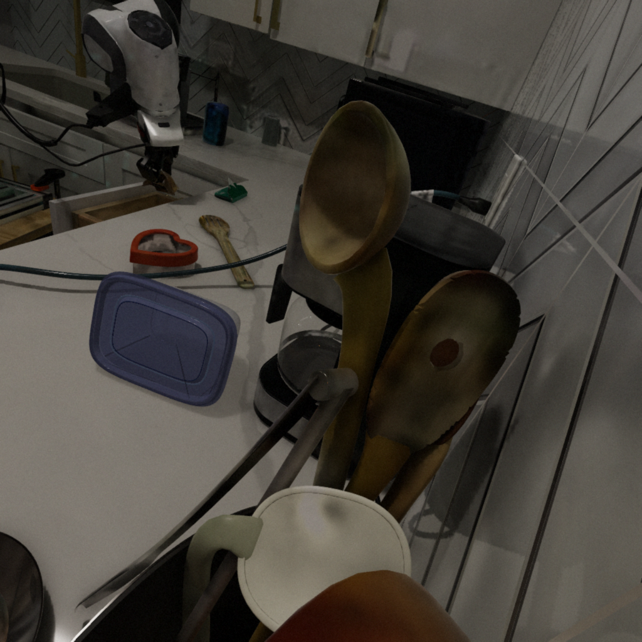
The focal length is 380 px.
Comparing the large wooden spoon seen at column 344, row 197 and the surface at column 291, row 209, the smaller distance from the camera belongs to the large wooden spoon seen at column 344, row 197.
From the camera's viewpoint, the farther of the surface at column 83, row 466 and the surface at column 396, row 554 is the surface at column 83, row 466.
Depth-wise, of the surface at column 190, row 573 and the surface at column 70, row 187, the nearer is the surface at column 190, row 573.
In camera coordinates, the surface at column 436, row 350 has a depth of 21.7 centimetres.
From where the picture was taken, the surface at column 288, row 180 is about 126.7 centimetres away.
